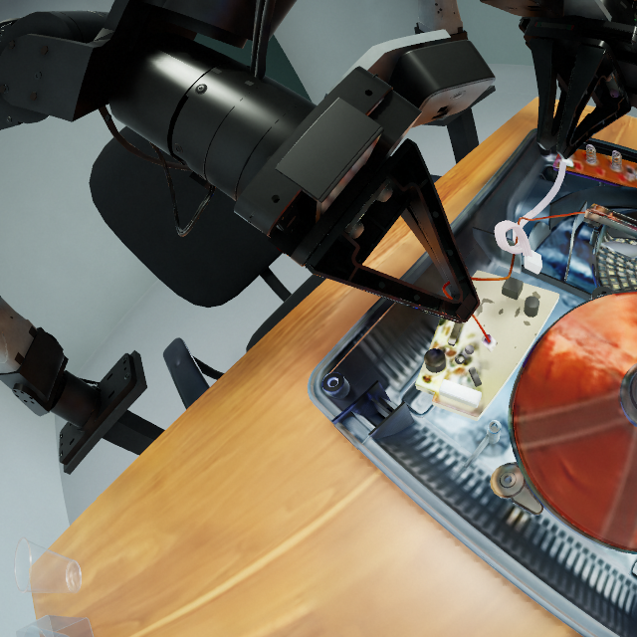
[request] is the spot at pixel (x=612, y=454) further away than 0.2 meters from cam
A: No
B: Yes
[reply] A
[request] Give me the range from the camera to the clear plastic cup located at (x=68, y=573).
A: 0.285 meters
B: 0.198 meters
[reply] B
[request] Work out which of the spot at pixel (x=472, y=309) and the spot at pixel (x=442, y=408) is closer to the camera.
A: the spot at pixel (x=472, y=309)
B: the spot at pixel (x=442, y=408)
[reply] A
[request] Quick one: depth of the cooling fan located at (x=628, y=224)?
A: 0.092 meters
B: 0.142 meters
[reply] B
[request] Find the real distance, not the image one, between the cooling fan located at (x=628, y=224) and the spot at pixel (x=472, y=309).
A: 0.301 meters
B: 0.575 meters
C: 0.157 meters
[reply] C
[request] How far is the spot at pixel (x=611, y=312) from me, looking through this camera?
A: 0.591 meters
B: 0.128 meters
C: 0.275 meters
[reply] B
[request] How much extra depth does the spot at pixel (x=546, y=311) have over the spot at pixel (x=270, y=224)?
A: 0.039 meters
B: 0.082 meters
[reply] B
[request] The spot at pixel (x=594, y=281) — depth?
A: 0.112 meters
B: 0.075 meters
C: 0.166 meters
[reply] C
